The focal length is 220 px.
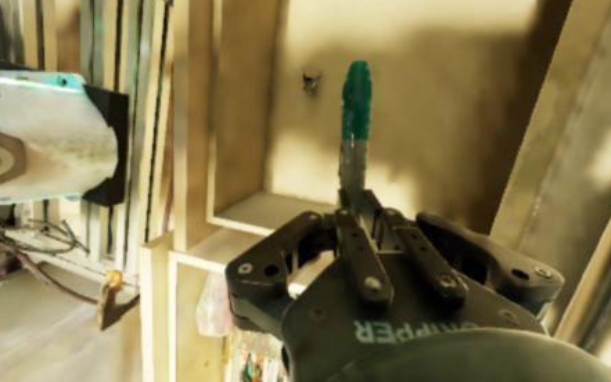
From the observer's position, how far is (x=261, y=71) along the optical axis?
334 mm

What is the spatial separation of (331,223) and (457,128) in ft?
1.072

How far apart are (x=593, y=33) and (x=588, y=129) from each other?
0.058 m

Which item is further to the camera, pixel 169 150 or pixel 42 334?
pixel 42 334

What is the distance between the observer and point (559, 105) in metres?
0.133

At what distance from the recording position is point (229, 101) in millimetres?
274

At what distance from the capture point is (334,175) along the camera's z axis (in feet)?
1.277

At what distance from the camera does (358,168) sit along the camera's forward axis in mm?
155

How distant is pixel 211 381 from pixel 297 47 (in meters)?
0.710

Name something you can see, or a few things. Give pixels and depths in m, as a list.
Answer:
- green marker (352, 129): 0.147 m

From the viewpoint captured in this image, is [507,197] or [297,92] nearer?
[507,197]

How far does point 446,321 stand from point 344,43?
1.279 feet

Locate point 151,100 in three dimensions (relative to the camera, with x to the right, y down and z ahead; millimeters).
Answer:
(-226, -137, 331)

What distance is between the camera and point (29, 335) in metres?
1.001

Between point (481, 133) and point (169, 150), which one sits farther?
point (169, 150)

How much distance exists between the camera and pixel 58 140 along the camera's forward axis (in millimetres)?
275

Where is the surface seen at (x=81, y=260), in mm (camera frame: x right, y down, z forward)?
(-409, 125, 432)

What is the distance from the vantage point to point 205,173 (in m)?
0.276
